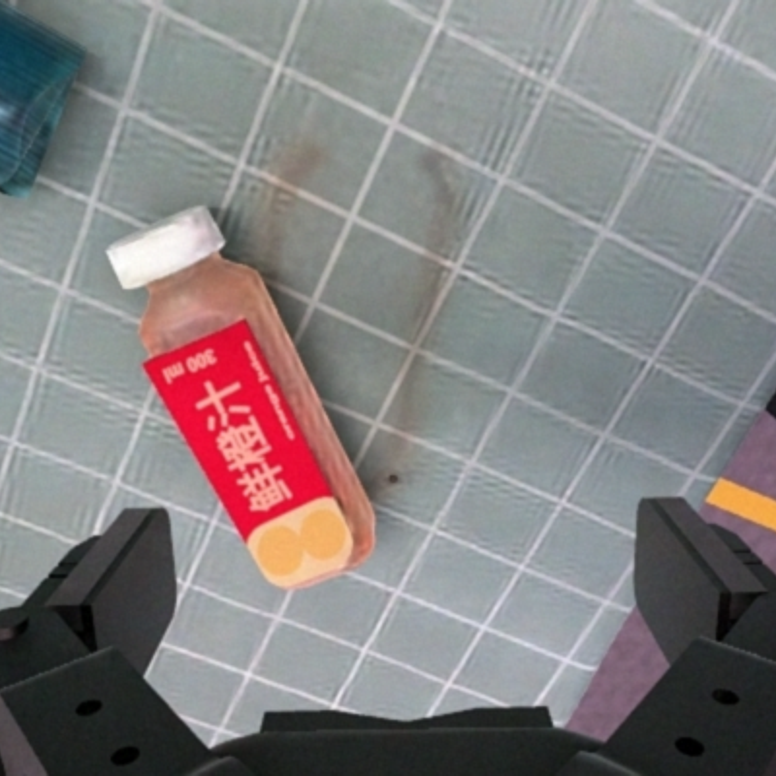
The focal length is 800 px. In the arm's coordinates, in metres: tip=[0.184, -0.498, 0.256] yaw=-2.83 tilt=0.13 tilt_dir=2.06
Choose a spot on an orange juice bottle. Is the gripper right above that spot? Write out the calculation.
Orange juice bottle: pixel (247, 392)
Where the gripper would land: (387, 285)
Error right in the picture ≈ -0.054 m
Error up in the picture ≈ -0.028 m
Picture right, in the arm's axes = (cos(yaw), sin(yaw)) = (cos(-2.83), sin(-2.83)) = (-0.952, -0.307)
Picture up, in the arm's axes = (-sin(yaw), cos(yaw)) = (0.307, -0.952)
Move = error right * picture right + error up * picture up = -0.054 * (-0.952, -0.307) + (-0.028) * (0.307, -0.952) = (0.043, 0.043) m
New position = tip + move = (0.184, -0.498) + (0.043, 0.043) = (0.227, -0.455) m
Distance to move = sqrt(0.043^2 + 0.043^2) = 0.061 m
Lined up (within 0.02 m)? 0.061 >= 0.02, so no
